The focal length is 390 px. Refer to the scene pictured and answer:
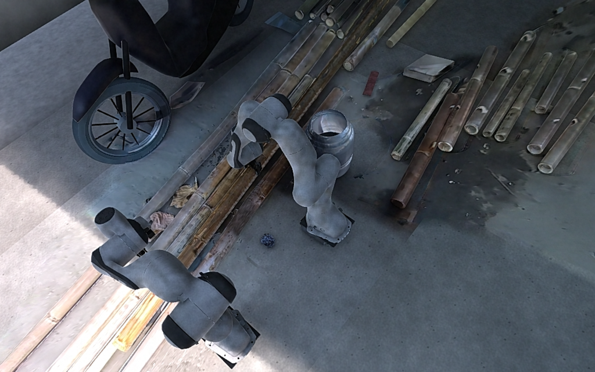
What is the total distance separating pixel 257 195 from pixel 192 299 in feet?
3.373

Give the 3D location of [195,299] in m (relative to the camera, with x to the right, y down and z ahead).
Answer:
(-0.267, 0.295, 1.016)

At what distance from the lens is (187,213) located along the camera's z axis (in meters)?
2.003

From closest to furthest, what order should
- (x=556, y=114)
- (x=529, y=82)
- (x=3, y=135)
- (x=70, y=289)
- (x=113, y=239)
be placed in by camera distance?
(x=113, y=239)
(x=70, y=289)
(x=556, y=114)
(x=529, y=82)
(x=3, y=135)

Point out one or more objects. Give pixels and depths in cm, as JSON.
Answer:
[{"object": "brown bamboo pole", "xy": [330, 71], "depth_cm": 241.7}, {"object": "bamboo tube", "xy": [570, 59], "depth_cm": 228.9}]

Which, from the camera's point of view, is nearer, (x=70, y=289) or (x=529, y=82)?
(x=70, y=289)

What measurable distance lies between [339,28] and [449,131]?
1080 millimetres

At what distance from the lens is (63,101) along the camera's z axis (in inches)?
104.62

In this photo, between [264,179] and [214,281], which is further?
[264,179]

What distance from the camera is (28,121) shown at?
2586mm

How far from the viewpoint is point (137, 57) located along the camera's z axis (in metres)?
2.006

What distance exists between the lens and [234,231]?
1.920 m

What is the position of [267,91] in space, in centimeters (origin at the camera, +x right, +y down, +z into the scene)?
(-18.5, -58.4, 240.7)

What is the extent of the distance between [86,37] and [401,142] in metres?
2.557

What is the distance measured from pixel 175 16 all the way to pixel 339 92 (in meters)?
1.085

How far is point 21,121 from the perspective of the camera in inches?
102.07

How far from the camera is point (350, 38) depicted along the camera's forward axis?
256.0cm

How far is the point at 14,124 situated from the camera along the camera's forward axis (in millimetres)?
2581
